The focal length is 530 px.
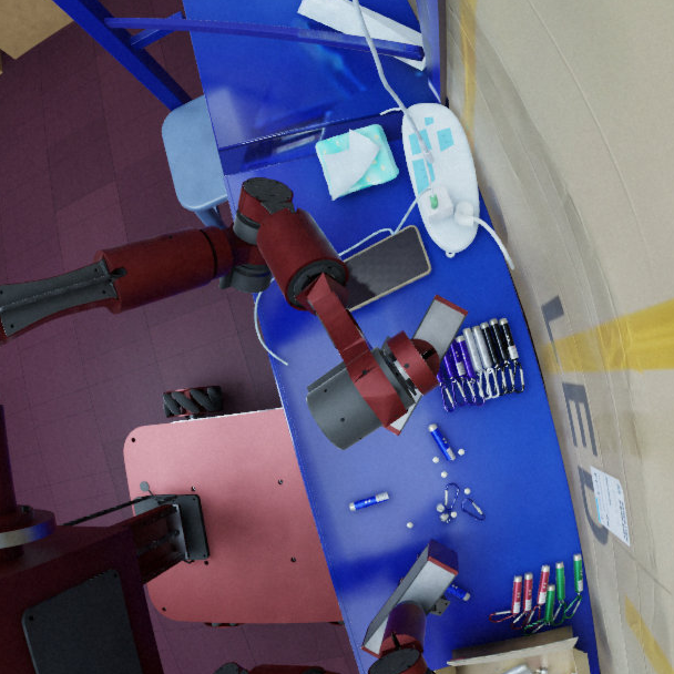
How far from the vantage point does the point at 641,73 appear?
0.240m

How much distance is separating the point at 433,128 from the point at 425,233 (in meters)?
0.170

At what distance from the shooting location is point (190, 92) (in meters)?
1.720

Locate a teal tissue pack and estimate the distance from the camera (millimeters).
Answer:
(371,152), 768 millimeters

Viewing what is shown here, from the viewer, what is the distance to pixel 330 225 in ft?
2.743

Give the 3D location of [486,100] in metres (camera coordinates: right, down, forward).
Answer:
(0.189, -0.288, 0.596)

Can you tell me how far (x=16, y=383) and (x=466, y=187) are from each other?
1791 millimetres

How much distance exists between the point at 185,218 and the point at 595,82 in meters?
1.555

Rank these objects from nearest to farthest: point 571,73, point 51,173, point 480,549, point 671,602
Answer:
point 571,73 < point 671,602 < point 480,549 < point 51,173

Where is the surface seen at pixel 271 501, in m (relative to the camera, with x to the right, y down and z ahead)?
(-0.151, 0.391, 1.215)

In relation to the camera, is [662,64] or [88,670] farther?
[88,670]

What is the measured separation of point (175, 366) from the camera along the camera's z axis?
1650 mm

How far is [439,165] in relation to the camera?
78.1 centimetres

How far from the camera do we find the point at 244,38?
901 mm

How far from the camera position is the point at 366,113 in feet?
2.766

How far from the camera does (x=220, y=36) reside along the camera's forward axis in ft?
2.993

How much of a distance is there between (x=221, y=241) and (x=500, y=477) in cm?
52.3

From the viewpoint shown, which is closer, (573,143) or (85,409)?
(573,143)
